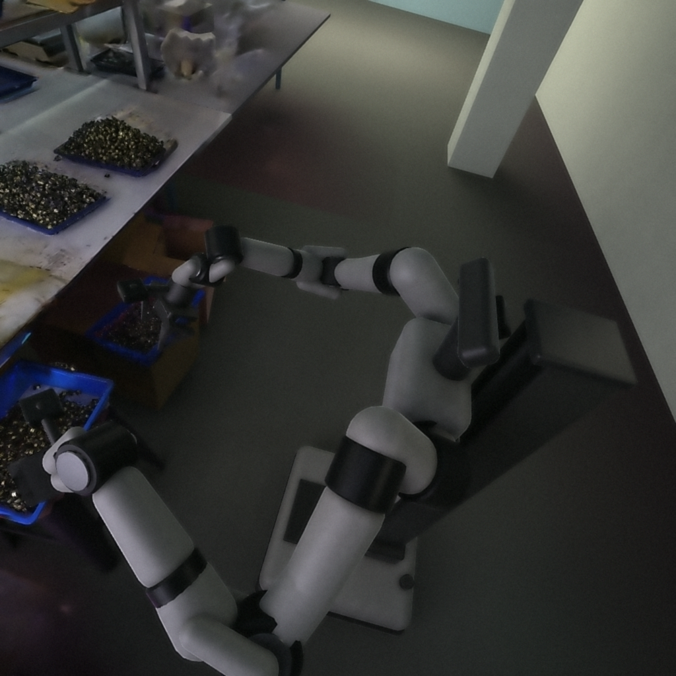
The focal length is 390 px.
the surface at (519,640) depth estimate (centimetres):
134
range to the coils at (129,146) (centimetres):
142
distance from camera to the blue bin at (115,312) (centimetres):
136
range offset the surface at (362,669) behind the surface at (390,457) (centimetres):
78
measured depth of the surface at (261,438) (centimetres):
163
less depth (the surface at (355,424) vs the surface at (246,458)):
surface at (355,424)
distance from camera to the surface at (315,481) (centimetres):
136
